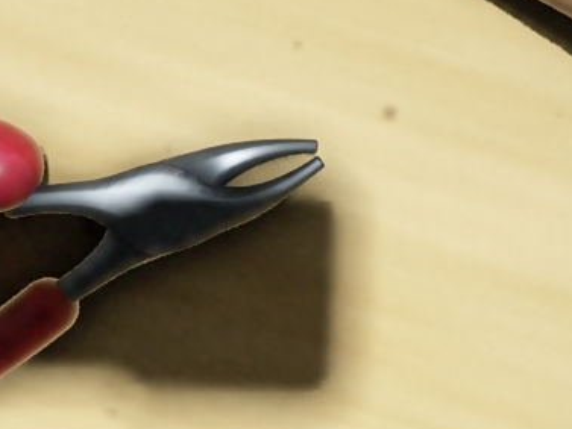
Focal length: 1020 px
If I'm looking through this camera, how far away is the red handled pliers located at [2, 153]? In mm, please. Tell me briefly.
Answer: I'd estimate 206 mm.
Distance of the surface at [194, 185] relative to the red handled pliers located at [2, 153]? In mm, please. Tell me briefly.
Answer: 41 mm or so.
Along the viewing direction, how far away is the surface at [468, 196]? In mm, please. Tell me briefly.
Answer: I'd estimate 229 mm.
Give me the range from the camera to the surface at [440, 200]. In mm, please. Tell me briefly.
Answer: Looks like 229 mm.
The surface at [52, 387] is how far from the camera? In mm, please. Tell me briefly.
Answer: 231 mm or so.
Please give distance of the surface at [52, 387] from the surface at [440, 200]. In mm, please. Tell me briefly.
Answer: About 97 mm apart.
